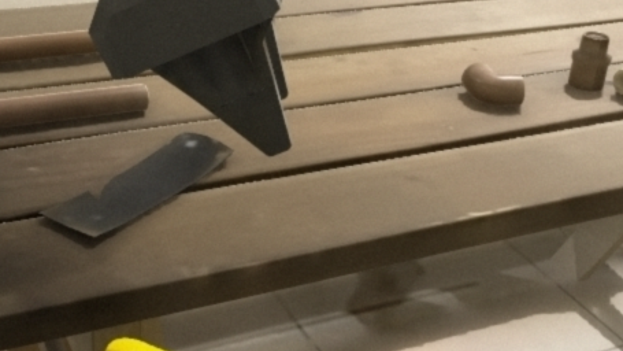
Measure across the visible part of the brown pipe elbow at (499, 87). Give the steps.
Physical size ≈ 5.6 cm
Endpoints: (461, 77), (524, 94)
Size in the image = √((524 − 461)² + (94 − 77)²) = 65 px
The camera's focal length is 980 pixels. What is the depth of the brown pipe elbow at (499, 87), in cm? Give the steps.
Distance = focal length × physical size ÷ size in the image = 980 × 5.6 ÷ 65 = 84.4 cm
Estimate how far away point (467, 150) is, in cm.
74.6
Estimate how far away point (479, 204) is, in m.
0.672
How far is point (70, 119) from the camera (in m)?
0.746
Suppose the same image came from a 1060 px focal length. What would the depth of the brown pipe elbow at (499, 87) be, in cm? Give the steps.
Distance = focal length × physical size ÷ size in the image = 1060 × 5.6 ÷ 65 = 91.3 cm
